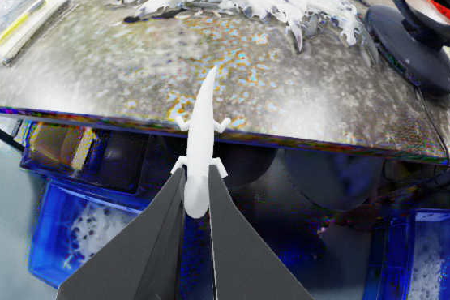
Does the desk fan at (423,48) appear on the left or right relative to the tool tip? Answer in a sentence.
Relative to the end effector, the desk fan at (423,48) falls on the right.
In the approach direction, what's the distance between the fingertips and the desk fan at (423,48)? (Unit: cm) No need to be exact. Answer in a sentence.
The approach depth from the fingertips to the desk fan at (423,48) is about 17 centimeters.
